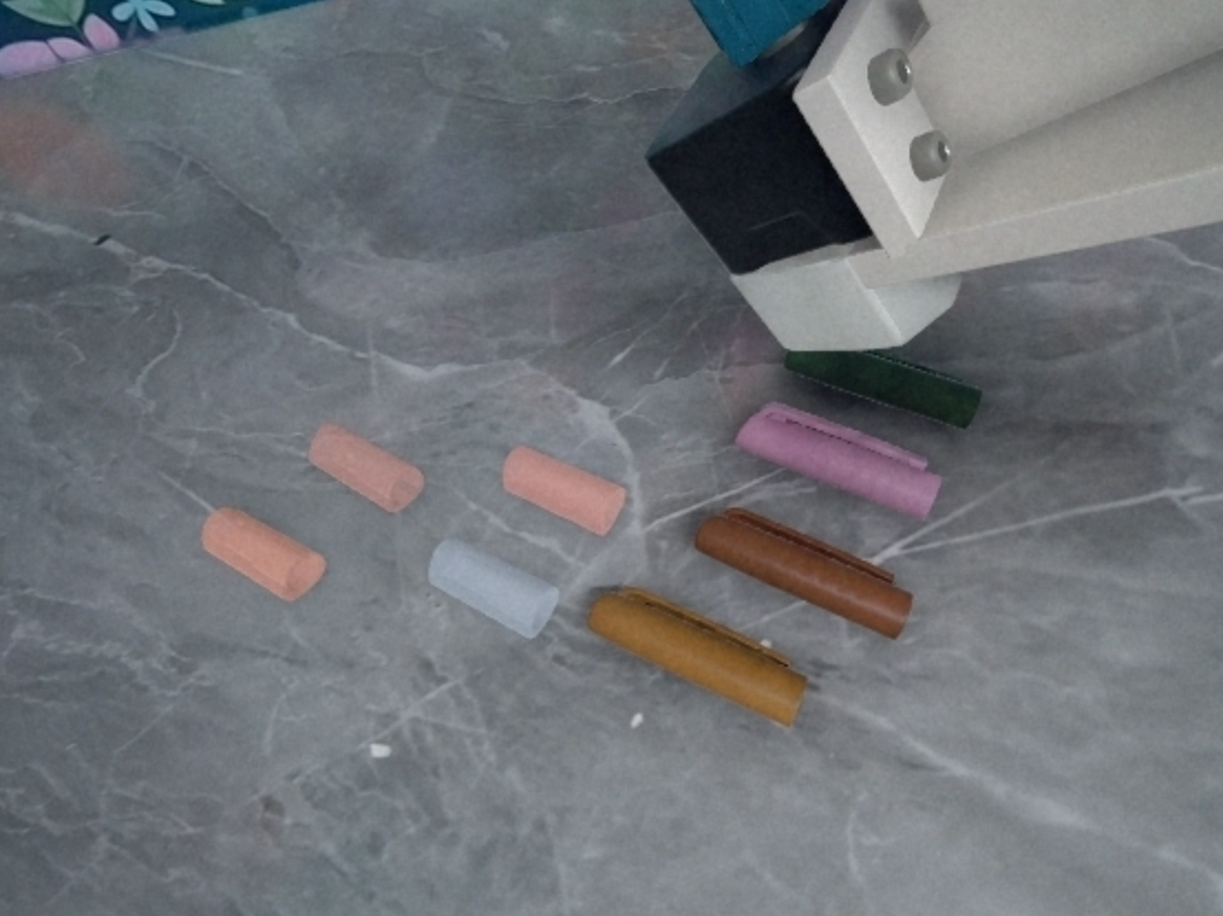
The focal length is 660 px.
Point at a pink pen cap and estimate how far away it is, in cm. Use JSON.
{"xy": [879, 471], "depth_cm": 18.6}
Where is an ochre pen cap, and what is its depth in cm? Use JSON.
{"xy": [650, 619], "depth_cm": 17.4}
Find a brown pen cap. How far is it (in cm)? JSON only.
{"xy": [753, 548], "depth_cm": 17.9}
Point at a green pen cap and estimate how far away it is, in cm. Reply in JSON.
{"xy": [846, 369], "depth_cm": 20.4}
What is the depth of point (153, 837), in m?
0.174
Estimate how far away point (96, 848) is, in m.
0.174
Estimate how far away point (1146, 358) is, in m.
0.208
